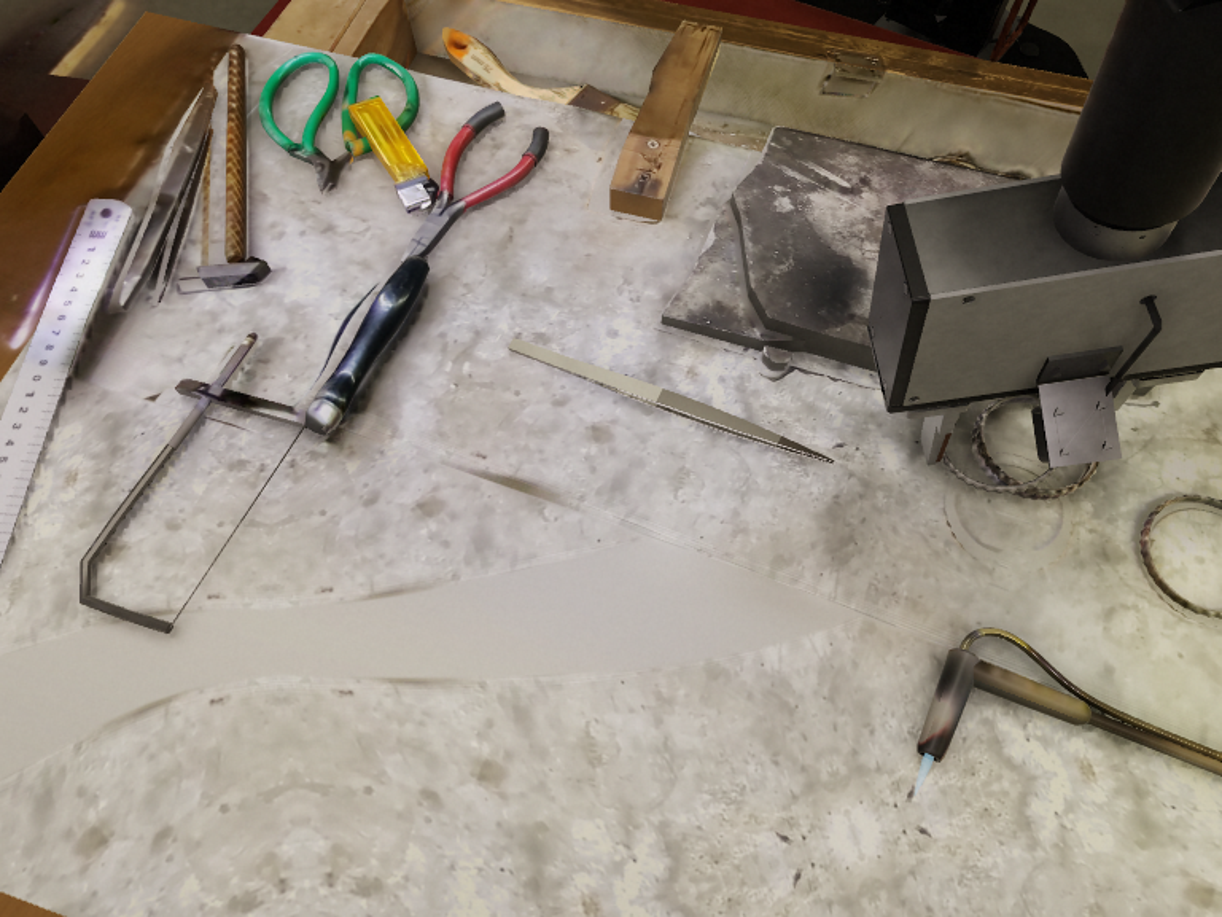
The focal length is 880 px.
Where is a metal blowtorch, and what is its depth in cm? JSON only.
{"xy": [960, 663], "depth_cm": 40.8}
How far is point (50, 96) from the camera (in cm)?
165.6
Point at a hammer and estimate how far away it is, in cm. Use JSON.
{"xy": [236, 218], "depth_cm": 53.2}
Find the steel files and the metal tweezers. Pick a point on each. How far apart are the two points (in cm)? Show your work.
Steel files: at (185, 140), depth ≈ 56.9 cm
Metal tweezers: at (649, 392), depth ≈ 48.2 cm
Difference across the image ≈ 34.0 cm
Depth difference = 56.9 − 48.2 = 8.7 cm
Total distance = √(difference across the image² + depth difference²) = √(34.0² + 8.7²) = 35.1 cm
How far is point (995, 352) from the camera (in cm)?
33.4
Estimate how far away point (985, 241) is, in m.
0.305
